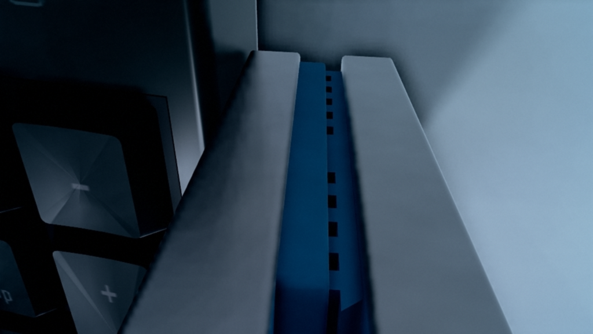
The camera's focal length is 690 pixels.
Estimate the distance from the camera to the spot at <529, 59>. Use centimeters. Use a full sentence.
The spot at <529, 59> lies at roughly 8.1 cm from the camera.
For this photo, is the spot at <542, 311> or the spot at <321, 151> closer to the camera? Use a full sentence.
Between the spot at <321, 151> and the spot at <542, 311>, the nearer to the camera turns out to be the spot at <321, 151>.
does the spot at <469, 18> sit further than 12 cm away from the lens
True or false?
false
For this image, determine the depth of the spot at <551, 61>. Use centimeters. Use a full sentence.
The estimated depth of the spot at <551, 61> from the camera is 8.0 cm.
